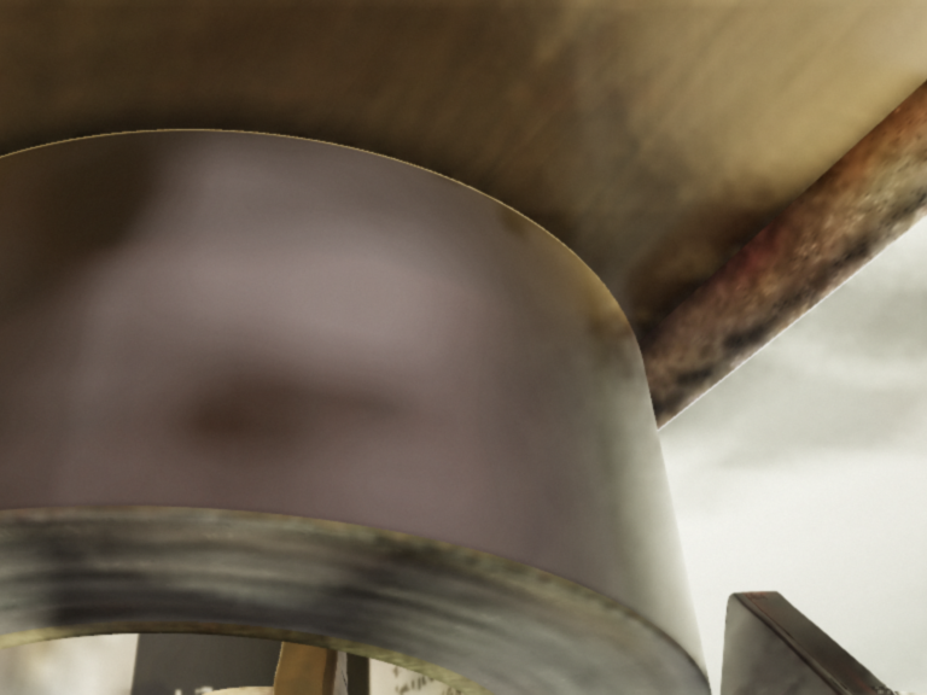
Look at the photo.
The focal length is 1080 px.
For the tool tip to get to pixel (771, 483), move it five centimetres to the right, two centimetres up and two centimetres forward.
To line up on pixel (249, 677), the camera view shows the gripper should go down.
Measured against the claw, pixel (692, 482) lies right.
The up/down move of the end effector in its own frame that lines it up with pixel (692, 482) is two centimetres up.
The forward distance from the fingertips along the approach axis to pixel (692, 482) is two centimetres.
